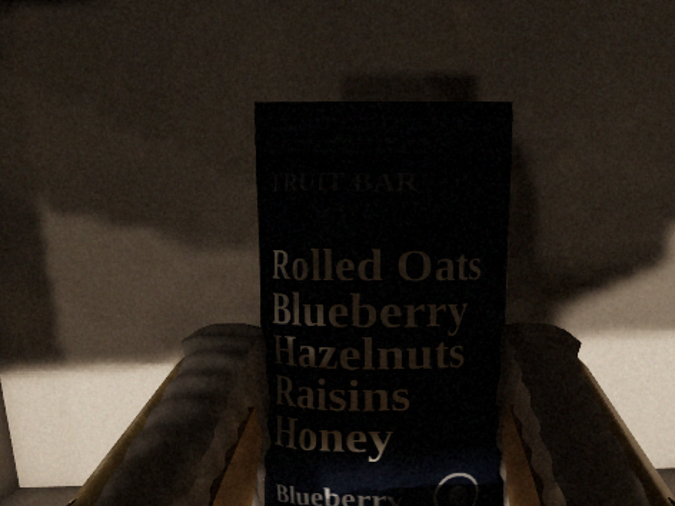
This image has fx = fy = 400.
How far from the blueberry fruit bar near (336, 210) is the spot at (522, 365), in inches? ~2.0 inches
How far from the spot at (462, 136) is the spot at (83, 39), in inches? ~8.7 inches
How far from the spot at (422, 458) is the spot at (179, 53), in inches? ~8.5 inches
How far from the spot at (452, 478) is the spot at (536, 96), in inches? ~6.7 inches
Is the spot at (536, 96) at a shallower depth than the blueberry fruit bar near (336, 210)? no
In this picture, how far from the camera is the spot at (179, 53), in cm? ~21.5 centimetres
